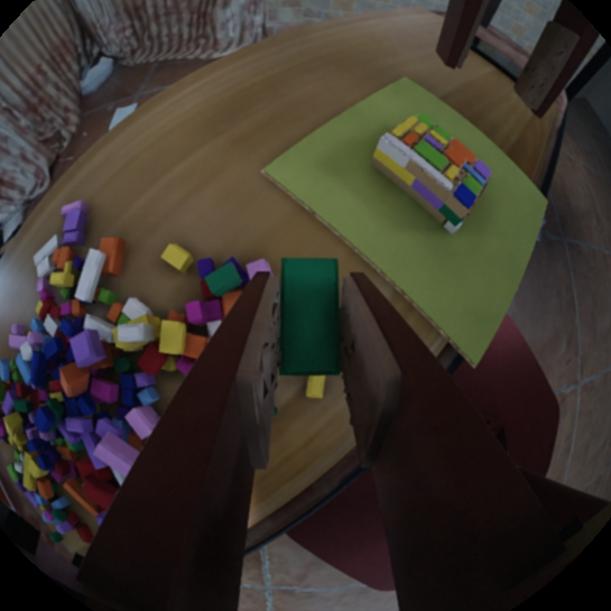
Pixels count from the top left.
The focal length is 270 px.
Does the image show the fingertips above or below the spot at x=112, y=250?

Below

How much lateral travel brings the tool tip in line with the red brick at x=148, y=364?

Left: 0.084 m

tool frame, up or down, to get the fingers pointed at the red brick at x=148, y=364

Down

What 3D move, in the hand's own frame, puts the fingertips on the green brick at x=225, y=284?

Left: 0.040 m, down: 0.013 m, forward: 0.059 m

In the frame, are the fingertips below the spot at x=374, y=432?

No

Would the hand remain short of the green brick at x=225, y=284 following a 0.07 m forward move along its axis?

No

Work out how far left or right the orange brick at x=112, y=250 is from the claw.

Left: 0.123 m

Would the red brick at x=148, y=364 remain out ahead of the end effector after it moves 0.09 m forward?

No

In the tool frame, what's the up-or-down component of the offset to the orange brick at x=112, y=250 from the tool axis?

Up: 0.003 m

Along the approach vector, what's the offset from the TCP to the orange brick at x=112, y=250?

Approx. 0.077 m

